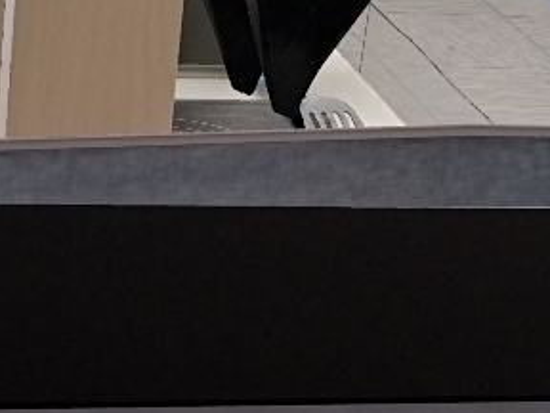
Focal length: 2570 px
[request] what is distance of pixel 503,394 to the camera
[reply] about 30 inches
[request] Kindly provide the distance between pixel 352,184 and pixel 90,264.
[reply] about 6 inches
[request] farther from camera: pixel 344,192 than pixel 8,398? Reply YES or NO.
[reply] YES
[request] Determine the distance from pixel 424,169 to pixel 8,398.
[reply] about 11 inches
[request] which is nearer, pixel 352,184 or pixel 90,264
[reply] pixel 90,264
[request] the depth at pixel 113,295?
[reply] about 32 inches
